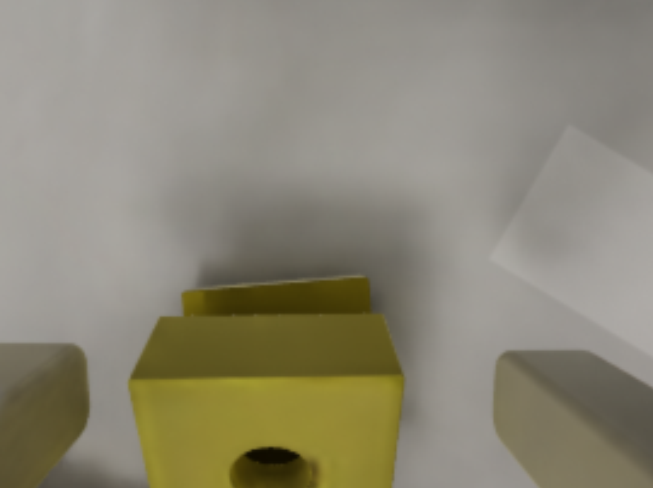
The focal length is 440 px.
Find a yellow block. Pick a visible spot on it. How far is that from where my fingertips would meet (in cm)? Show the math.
Where the fingertips would meet: at (291, 386), depth ~ 8.6 cm
Yellow block: at (272, 390), depth ~ 8.0 cm
Ahead = object depth - fingertip depth = 8.0 - 8.6 = -0.6 cm
Right of the fingertips ~ -0.3 cm
Down from the fingertips ~ -0.1 cm
Distance = sqrt(ahead**2 + right**2 + down**2) = sqrt((-0.6)**2 + (-0.3)**2 + (-0.1)**2) = 0.7 cm
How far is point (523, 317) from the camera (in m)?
0.13
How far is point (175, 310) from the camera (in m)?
0.13
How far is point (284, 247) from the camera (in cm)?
12.8
